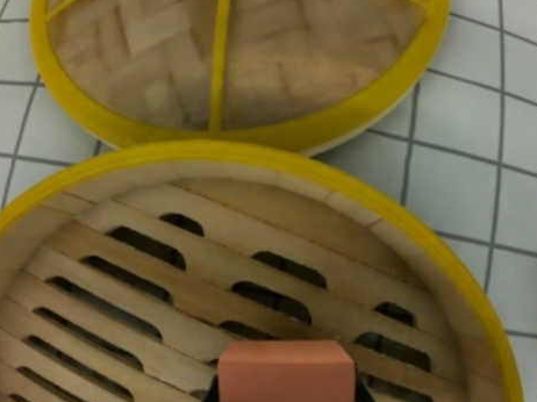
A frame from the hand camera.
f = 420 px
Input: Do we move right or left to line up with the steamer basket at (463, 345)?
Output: Right.
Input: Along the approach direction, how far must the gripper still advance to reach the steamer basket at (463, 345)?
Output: 2.3 centimeters.
